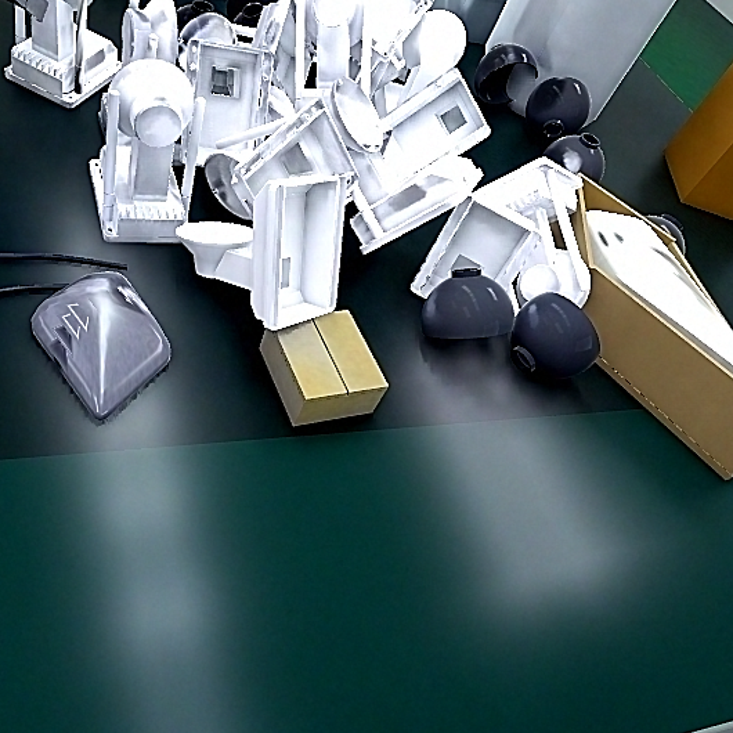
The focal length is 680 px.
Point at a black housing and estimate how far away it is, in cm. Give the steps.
Location: (553, 103)
Edges: (525, 108), (590, 108)
Size in pixels = 590 - 525 = 65 px
Actual size ≈ 9.8 cm
Depth = focal length * actual size / size in pixels = 680 * 9.8 / 65 = 102.5 cm
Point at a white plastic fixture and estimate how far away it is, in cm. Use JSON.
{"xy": [320, 143], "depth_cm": 72.1}
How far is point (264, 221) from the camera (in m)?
0.612
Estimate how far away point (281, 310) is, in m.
0.682
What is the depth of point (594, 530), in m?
0.679
